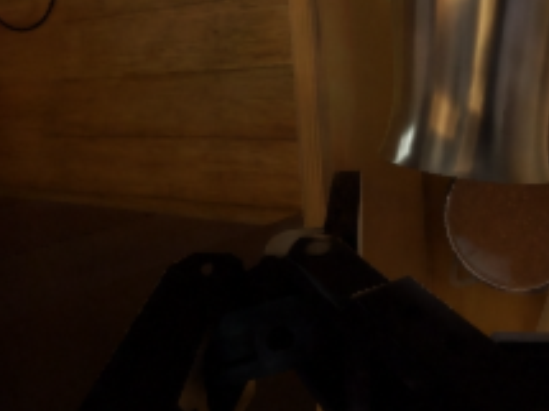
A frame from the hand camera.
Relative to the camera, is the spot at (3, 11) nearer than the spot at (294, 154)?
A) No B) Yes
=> A) No
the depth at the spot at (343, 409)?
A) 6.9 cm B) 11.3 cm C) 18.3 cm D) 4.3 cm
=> B) 11.3 cm
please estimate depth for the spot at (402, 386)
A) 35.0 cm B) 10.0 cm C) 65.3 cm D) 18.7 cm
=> B) 10.0 cm
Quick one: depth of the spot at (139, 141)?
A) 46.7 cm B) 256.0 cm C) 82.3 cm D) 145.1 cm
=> D) 145.1 cm
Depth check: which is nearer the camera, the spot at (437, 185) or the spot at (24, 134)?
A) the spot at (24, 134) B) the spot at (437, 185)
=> B) the spot at (437, 185)
